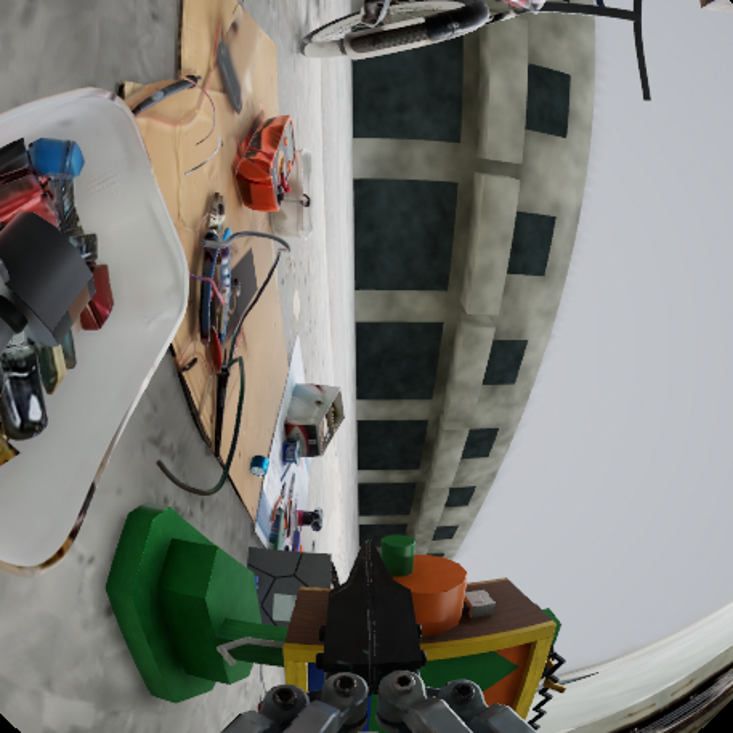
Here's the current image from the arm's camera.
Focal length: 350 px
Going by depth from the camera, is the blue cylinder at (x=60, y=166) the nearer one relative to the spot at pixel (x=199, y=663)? Yep.
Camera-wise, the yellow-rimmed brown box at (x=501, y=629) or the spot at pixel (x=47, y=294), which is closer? spot at pixel (x=47, y=294)
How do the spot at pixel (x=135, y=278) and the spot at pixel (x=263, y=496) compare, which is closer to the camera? spot at pixel (x=135, y=278)
